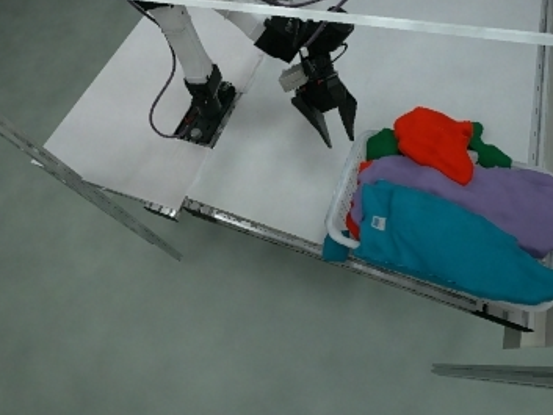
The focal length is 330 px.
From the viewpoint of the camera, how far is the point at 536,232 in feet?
1.835

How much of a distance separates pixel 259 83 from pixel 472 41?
584 millimetres

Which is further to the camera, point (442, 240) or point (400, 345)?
point (400, 345)

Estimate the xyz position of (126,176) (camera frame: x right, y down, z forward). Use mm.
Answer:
(-404, -86, 832)

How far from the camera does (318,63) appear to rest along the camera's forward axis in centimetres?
58.0

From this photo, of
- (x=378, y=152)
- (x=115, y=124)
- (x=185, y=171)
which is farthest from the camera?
(x=115, y=124)

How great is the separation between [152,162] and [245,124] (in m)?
0.267

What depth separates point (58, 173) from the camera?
771mm

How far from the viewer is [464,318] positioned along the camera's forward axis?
4.354ft

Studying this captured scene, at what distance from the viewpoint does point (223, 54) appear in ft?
3.209

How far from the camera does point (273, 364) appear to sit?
132.8cm

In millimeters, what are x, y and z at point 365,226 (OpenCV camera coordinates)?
(154, 29, 600)

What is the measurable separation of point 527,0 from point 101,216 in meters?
1.908

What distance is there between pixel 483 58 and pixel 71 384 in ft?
6.097

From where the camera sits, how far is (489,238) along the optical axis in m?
0.552

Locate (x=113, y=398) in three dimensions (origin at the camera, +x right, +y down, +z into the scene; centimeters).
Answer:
(-66.1, 75.5, 133.3)

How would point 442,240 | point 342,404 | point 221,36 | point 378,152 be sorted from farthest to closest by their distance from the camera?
point 342,404 > point 221,36 > point 378,152 > point 442,240

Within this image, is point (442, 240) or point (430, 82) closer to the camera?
point (442, 240)

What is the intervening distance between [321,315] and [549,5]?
1237 millimetres

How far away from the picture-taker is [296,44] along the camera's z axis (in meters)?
0.578

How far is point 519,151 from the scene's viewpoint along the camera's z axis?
74.5 centimetres

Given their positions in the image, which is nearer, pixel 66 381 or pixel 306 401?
pixel 306 401

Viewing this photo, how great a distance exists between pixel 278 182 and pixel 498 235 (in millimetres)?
428
